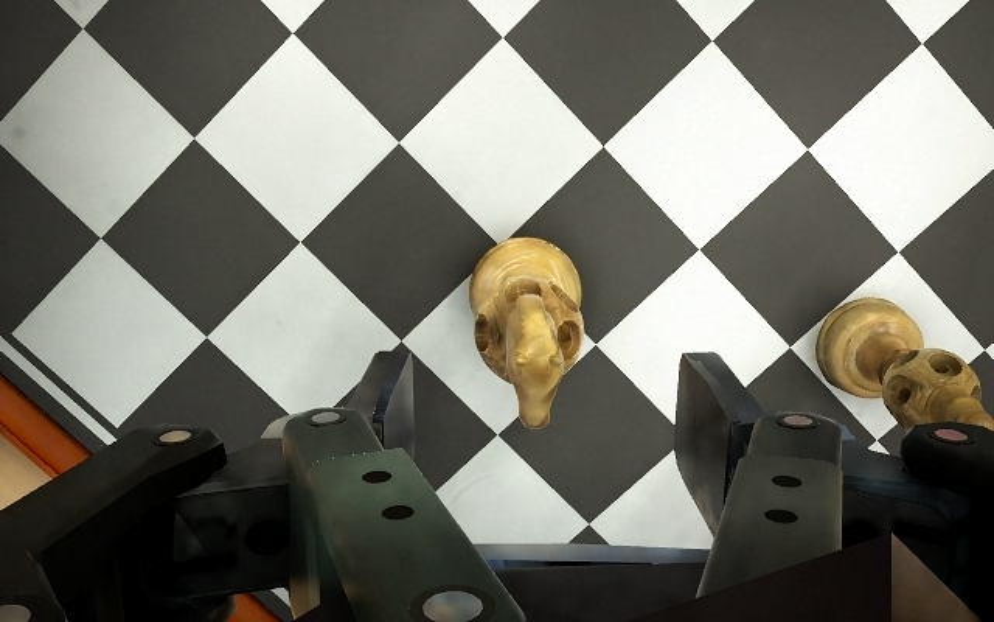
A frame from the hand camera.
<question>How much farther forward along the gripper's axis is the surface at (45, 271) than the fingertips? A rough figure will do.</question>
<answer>9cm from the fingertips.</answer>
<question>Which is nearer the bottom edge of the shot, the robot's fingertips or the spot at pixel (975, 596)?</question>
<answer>The spot at pixel (975, 596) is closer to the bottom edge than the robot's fingertips.</answer>
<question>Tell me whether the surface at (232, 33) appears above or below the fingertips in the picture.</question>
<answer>The surface at (232, 33) appears above the fingertips in the picture.</answer>
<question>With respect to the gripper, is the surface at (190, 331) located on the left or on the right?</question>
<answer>Looks like left.</answer>
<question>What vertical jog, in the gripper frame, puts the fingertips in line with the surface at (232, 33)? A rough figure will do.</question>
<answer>Shift 7cm up.</answer>
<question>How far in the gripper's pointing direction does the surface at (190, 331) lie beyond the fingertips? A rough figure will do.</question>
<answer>9cm more.</answer>
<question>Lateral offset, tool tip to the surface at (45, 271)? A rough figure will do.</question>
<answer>About 14cm to the left, I think.</answer>
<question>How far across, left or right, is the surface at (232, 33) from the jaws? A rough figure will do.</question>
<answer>8cm to the left, approximately.</answer>
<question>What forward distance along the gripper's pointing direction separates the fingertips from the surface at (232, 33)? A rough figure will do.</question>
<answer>9cm ahead.</answer>
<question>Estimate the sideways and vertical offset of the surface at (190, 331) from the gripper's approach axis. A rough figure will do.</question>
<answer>It's 10cm to the left and 1cm down.</answer>
